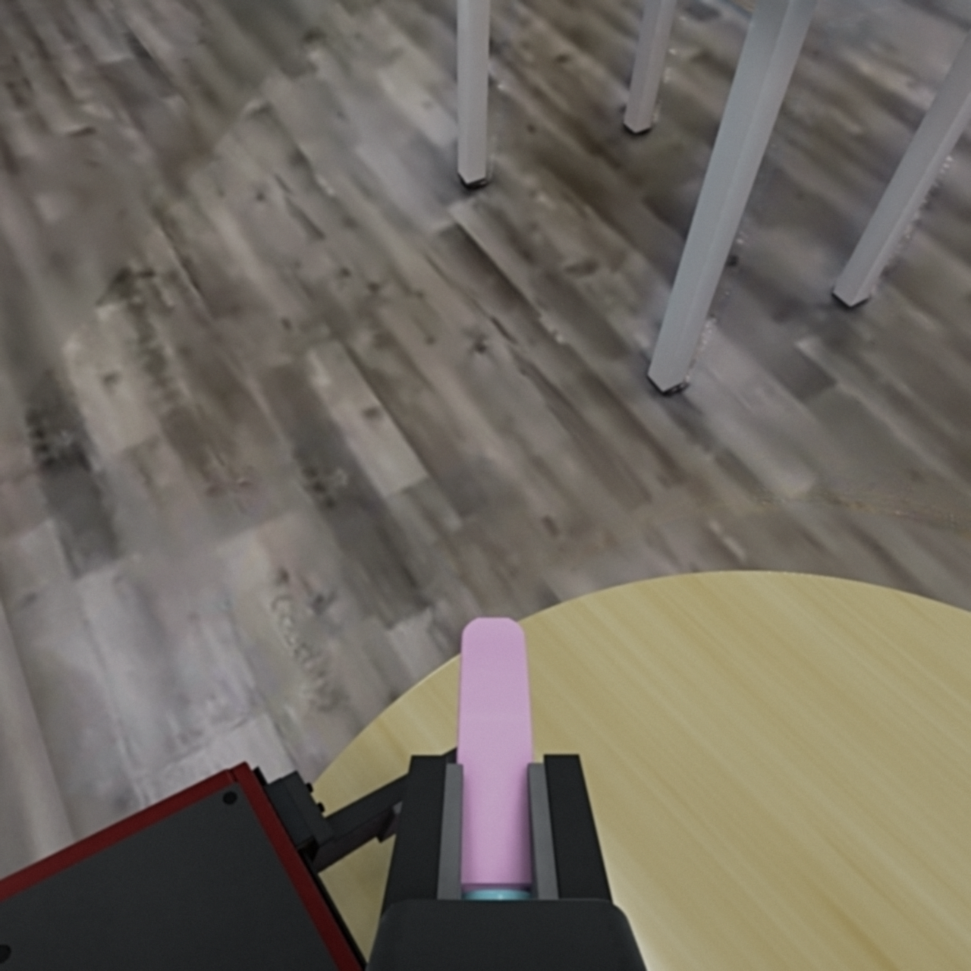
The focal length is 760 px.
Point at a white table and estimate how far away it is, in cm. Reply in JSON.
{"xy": [784, 21], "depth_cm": 88.9}
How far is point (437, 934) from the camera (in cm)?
6.6
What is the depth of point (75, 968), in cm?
20.5
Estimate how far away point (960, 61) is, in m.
1.202
